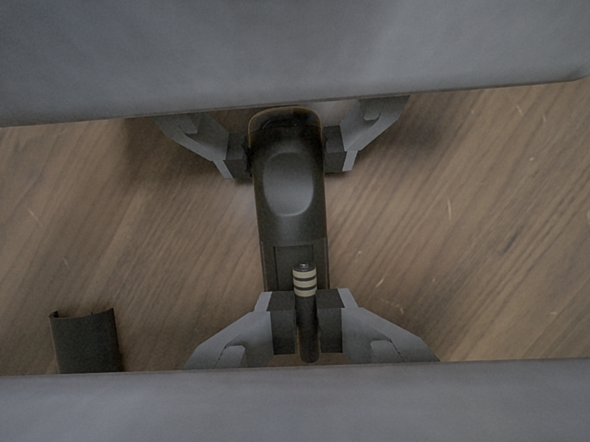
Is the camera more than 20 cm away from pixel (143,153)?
Nope
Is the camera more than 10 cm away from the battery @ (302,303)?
Nope
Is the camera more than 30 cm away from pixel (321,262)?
Nope
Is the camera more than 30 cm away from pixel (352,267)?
Nope
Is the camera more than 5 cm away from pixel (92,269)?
Yep
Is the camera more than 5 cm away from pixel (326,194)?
Yep
